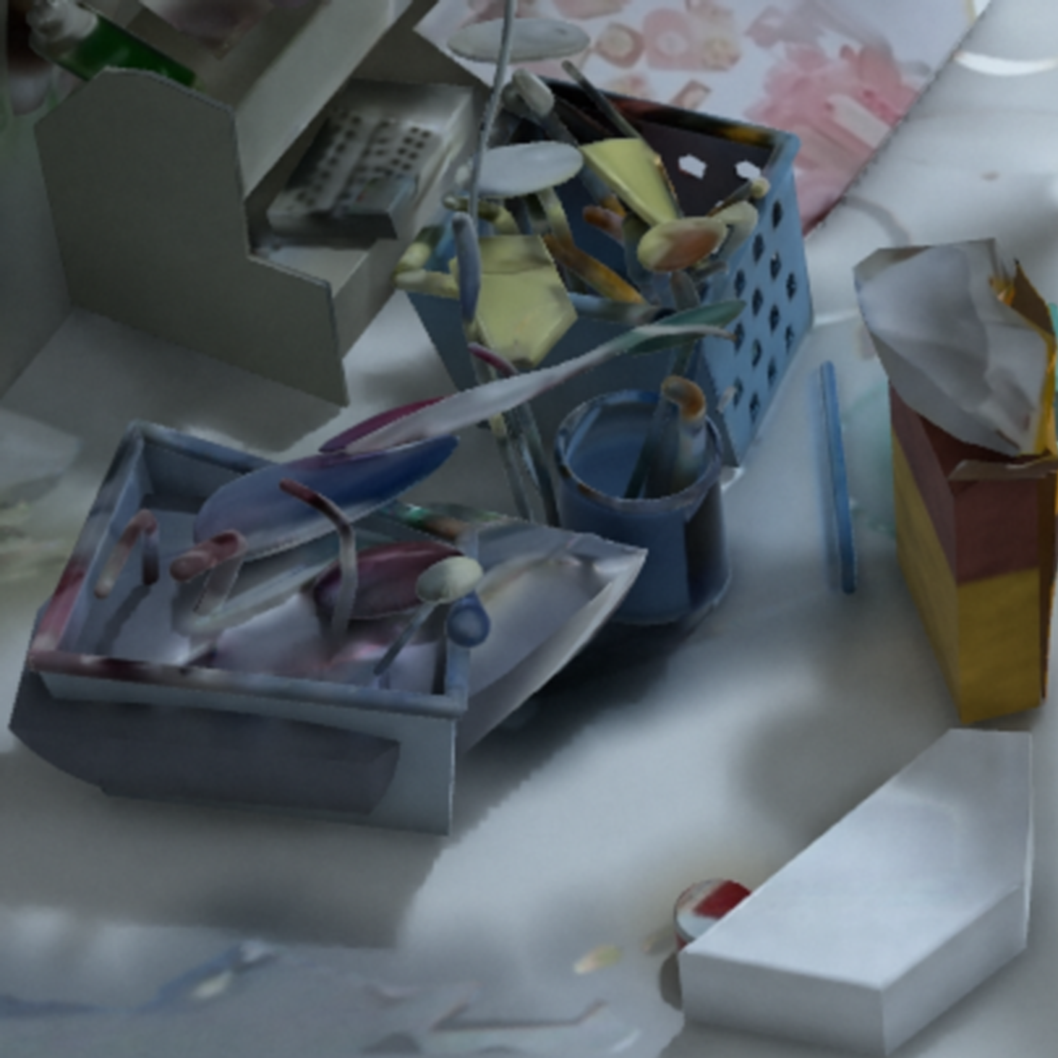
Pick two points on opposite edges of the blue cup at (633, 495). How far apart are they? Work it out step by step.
Real size: about 8.7 cm
Endpoints: (602, 394), (672, 621)
Size in pixels = sqrt((672 - 602)^2 + (621 - 394)^2) = 238 px
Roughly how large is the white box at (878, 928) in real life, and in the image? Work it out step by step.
Real size: about 12.3 cm
Endpoints: (753, 1031), (1031, 802)
Size in pixels = sqrt((1031 - 753)^2 + (1031 - 802)^2) = 360 px
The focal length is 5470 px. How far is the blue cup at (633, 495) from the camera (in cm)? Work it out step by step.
Distance = focal length * real size / size in pixels = 5470 * 8.7 / 238 = 200.0 cm
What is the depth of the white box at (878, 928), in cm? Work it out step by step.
Distance = focal length * real size / size in pixels = 5470 * 12.3 / 360 = 186.9 cm
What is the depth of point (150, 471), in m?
1.939
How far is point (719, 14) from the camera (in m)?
2.133
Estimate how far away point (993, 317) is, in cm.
185.9
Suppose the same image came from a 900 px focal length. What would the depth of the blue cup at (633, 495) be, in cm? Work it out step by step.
Distance = focal length * real size / size in pixels = 900 * 8.7 / 238 = 32.9 cm
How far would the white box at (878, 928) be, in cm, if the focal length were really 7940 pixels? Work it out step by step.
Distance = focal length * real size / size in pixels = 7940 * 12.3 / 360 = 271.3 cm
